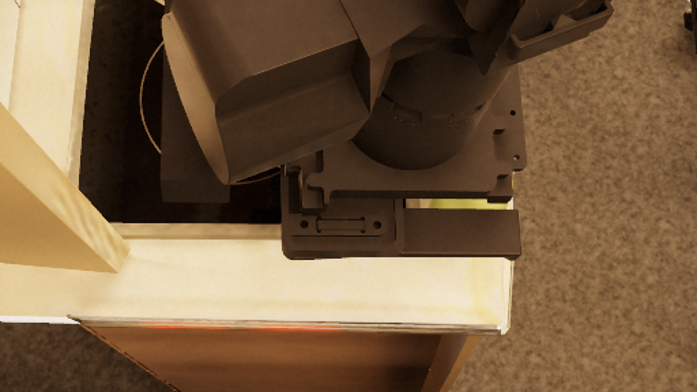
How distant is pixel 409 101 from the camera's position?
369 mm

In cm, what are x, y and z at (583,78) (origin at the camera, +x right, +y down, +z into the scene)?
(29.2, -14.6, 132.5)

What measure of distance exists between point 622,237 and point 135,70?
2.666 feet

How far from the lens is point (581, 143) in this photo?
4.263ft

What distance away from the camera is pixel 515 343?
1229 millimetres

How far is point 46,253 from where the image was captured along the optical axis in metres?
0.53

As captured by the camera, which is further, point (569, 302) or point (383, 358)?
point (569, 302)

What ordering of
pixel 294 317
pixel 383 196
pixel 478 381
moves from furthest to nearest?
pixel 478 381 > pixel 294 317 > pixel 383 196

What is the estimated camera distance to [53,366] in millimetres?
1231

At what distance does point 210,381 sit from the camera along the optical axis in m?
1.05

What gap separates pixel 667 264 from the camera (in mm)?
1253

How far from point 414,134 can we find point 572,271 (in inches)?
35.42

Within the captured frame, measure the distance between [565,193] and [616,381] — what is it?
0.23 m

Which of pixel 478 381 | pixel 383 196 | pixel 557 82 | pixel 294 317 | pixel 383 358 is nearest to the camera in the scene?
pixel 383 196

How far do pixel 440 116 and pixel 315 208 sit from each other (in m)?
0.07

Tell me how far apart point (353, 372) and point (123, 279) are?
0.45 m

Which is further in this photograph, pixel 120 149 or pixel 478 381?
pixel 478 381

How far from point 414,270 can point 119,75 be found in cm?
19.6

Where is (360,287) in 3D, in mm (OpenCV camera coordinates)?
(6, 48, 558)

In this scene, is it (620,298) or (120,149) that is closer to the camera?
(120,149)

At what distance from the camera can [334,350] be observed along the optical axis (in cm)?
85.7

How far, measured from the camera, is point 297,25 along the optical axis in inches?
12.00

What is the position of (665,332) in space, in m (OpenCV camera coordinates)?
(0.365, 0.158, 1.229)
